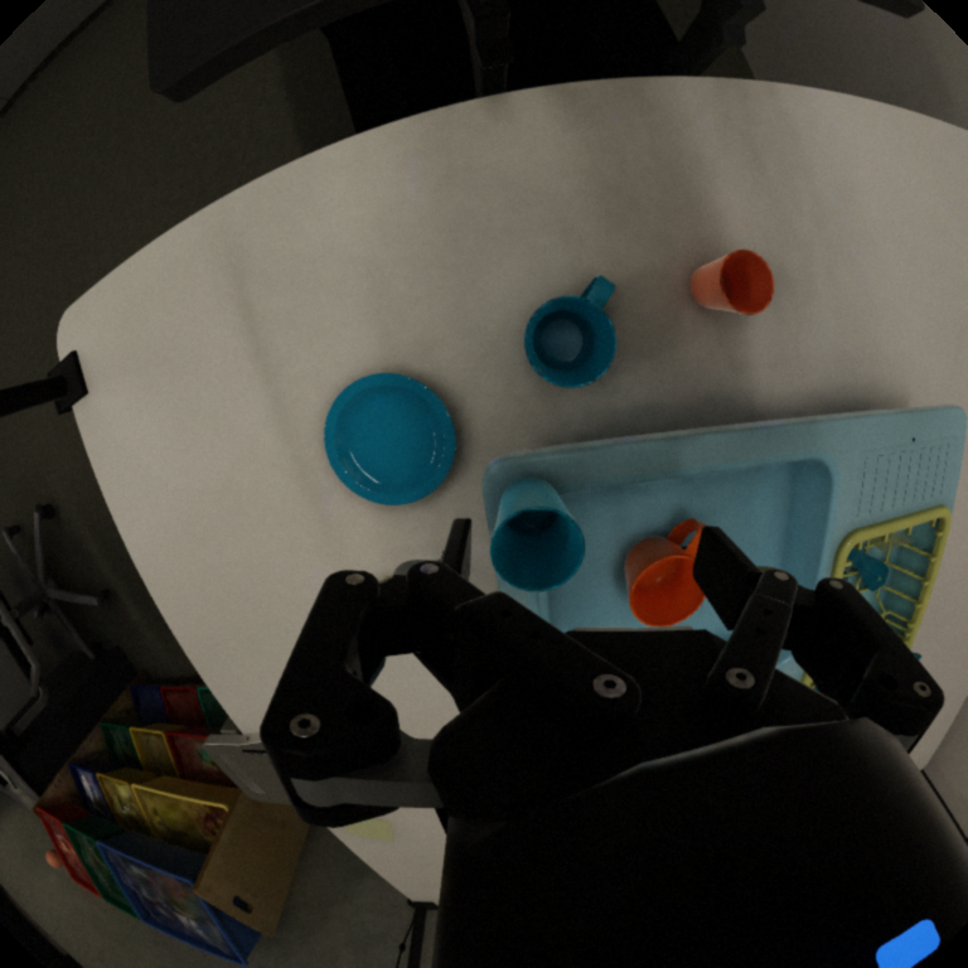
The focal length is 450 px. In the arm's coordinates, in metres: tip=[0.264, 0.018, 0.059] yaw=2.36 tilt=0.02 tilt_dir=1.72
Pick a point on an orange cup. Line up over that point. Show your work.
Orange cup: pixel (739, 269)
Going straight down, the gripper lands at: (561, 472)
Gap right in the image ≈ 0.124 m
Gap up in the image ≈ 0.132 m
Image right, in the arm's axes = (cos(yaw), sin(yaw)) = (cos(2.36), sin(2.36)) = (-0.710, 0.704)
Image up, in the arm's axes = (-sin(yaw), cos(yaw)) = (-0.704, -0.710)
Move = gap right × image right + gap up × image up = 0.124 × (-0.710, 0.704) + 0.132 × (-0.704, -0.710) = (-0.181, -0.006) m
Target = tip + move = (0.264, 0.018) + (-0.181, -0.006) = (0.083, 0.012) m
Distance to move = √((-0.181)² + (-0.006)²) = 0.181 m
Lined up already (within 0.02 m)? 0.181 ≥ 0.02, so no
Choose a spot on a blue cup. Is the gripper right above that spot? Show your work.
Blue cup: pixel (530, 558)
Going straight down, the gripper lands at: (561, 472)
Gap right in the image ≈ -0.016 m
Gap up in the image ≈ -0.035 m
Image right, in the arm's axes = (cos(yaw), sin(yaw)) = (cos(2.36), sin(2.36)) = (-0.710, 0.704)
Image up, in the arm's axes = (-sin(yaw), cos(yaw)) = (-0.704, -0.710)
Move = gap right × image right + gap up × image up = -0.016 × (-0.710, 0.704) + (-0.035) × (-0.704, -0.710) = (0.036, 0.014) m
Target = tip + move = (0.264, 0.018) + (0.036, 0.014) = (0.300, 0.032) m
Distance to move = √(0.036² + 0.014²) = 0.039 m
Lined up (within 0.02 m)? 0.039 ≥ 0.02, so no
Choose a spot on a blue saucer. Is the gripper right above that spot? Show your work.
Blue saucer: pixel (377, 450)
Going straight down, the gripper lands at: (561, 472)
Gap right in the image ≈ -0.121 m
Gap up in the image ≈ -0.016 m (measured parallel to the ground, though from here the point appears above the landing spot)
Image right, in the arm's axes = (cos(yaw), sin(yaw)) = (cos(2.36), sin(2.36)) = (-0.710, 0.704)
Image up, in the arm's axes = (-sin(yaw), cos(yaw)) = (-0.704, -0.710)
Move = gap right × image right + gap up × image up = -0.121 × (-0.710, 0.704) + (-0.016) × (-0.704, -0.710) = (0.097, -0.074) m
Target = tip + move = (0.264, 0.018) + (0.097, -0.074) = (0.361, -0.056) m
Distance to move = √(0.097² + (-0.074)²) = 0.122 m
Lined up (within 0.02 m)? 0.122 ≥ 0.02, so no
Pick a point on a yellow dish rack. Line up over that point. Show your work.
Yellow dish rack: pixel (889, 542)
Going straight down, the gripper lands at: (561, 472)
Gap right in the image ≈ 0.314 m
Gap up in the image ≈ -0.057 m
Image right, in the arm's axes = (cos(yaw), sin(yaw)) = (cos(2.36), sin(2.36)) = (-0.710, 0.704)
Image up, in the arm's axes = (-sin(yaw), cos(yaw)) = (-0.704, -0.710)
Move = gap right × image right + gap up × image up = 0.314 × (-0.710, 0.704) + (-0.057) × (-0.704, -0.710) = (-0.183, 0.262) m
Target = tip + move = (0.264, 0.018) + (-0.183, 0.262) = (0.081, 0.280) m
Distance to move = √((-0.183)² + 0.262²) = 0.320 m
Lined up already (within 0.02 m)? 0.320 ≥ 0.02, so no
